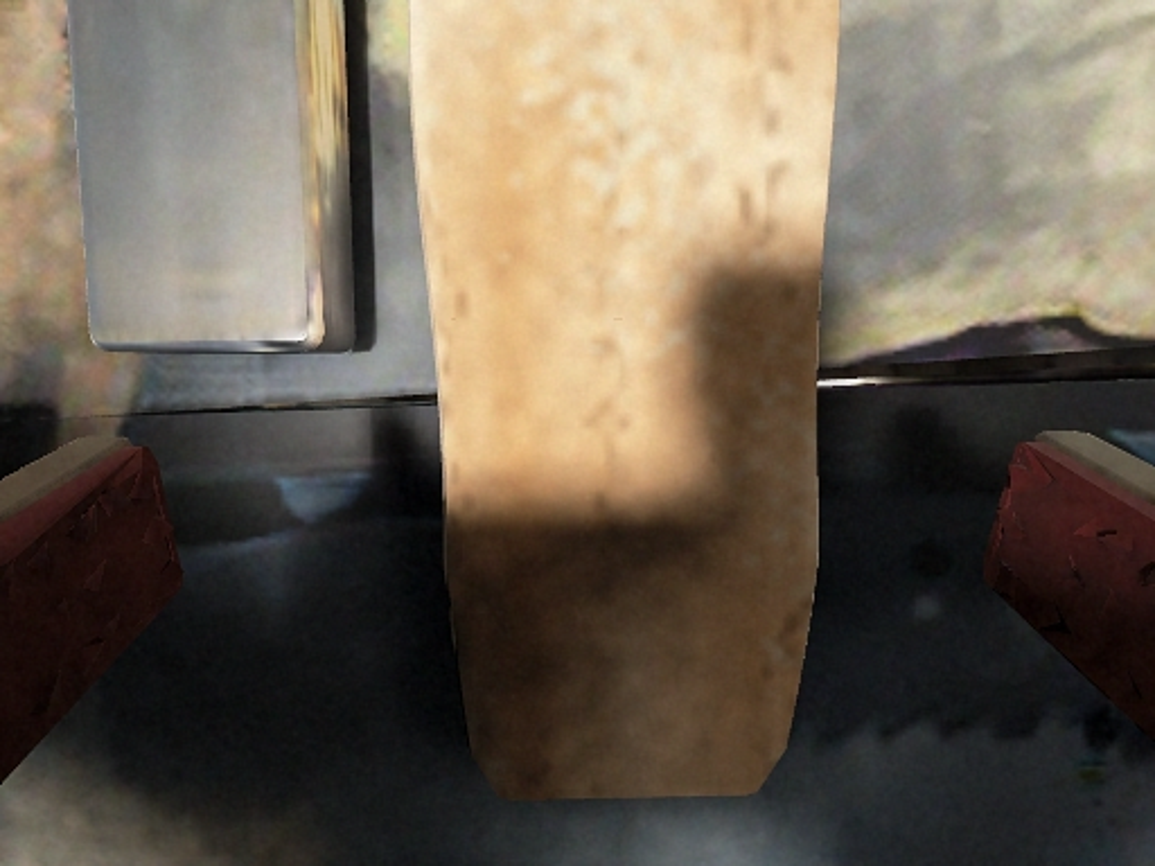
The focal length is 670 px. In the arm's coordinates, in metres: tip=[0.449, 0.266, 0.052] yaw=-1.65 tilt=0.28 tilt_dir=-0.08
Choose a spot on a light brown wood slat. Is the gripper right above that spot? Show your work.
Light brown wood slat: pixel (626, 540)
Going straight down, the gripper lands at: (580, 466)
Error right in the image ≈ 0.007 m
Error up in the image ≈ -0.011 m
Image right, in the arm's axes = (cos(yaw), sin(yaw)) = (cos(-1.65), sin(-1.65)) = (-0.079, -0.997)
Image up, in the arm's axes = (-sin(yaw), cos(yaw)) = (0.997, -0.079)
Move = error right × image right + error up × image up = 0.007 × (-0.079, -0.997) + (-0.011) × (0.997, -0.079) = (-0.012, -0.006) m
Target = tip + move = (0.449, 0.266) + (-0.012, -0.006) = (0.437, 0.260) m
Distance to move = √((-0.012)² + (-0.006)²) = 0.013 m
Lined up (within 0.02 m)? 0.013 < 0.02, so yes
